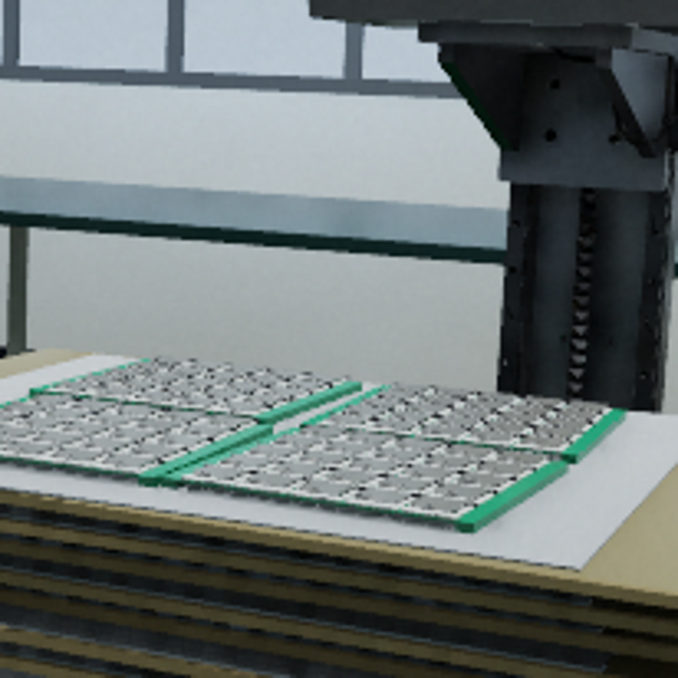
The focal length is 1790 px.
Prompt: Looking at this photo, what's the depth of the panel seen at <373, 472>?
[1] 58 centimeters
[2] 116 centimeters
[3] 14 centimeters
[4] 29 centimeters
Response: [1]

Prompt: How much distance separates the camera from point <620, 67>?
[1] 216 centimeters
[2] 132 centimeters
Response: [2]

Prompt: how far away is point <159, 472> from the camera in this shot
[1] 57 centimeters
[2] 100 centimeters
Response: [1]

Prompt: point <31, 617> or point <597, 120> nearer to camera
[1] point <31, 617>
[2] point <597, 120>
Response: [1]

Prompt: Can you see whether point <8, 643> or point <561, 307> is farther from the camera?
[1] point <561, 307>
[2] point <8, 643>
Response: [1]

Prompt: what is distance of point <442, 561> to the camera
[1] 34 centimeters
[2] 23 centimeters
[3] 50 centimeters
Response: [3]

